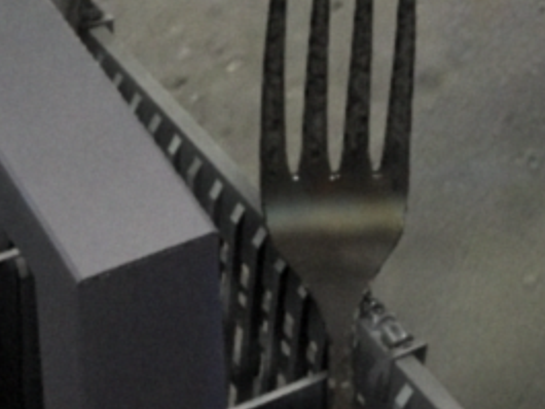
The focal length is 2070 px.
How far back from the lens is pixel [56, 237] (centimetres)? Return JSON.
Answer:
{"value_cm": 20.9}
Less than 47 centimetres between the lens and the fork located at [307, 220]? Return JSON.
Answer:
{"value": true}
How far would I have to move to get from pixel [56, 237] to the fork located at [307, 220] in a straight line (centimetres)? Return JSON.
Answer:
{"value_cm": 12.2}
depth check: pixel [48, 112] vs pixel [437, 243], which is farther
Return JSON.
Answer:
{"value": "pixel [437, 243]"}
Which has the lower depth value, pixel [177, 214] or pixel [471, 333]? Return JSON.
Answer:
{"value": "pixel [177, 214]"}
How far is pixel [539, 105] from me, looking through this camera (centimetres)? Return JSON.
Answer:
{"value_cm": 57.6}
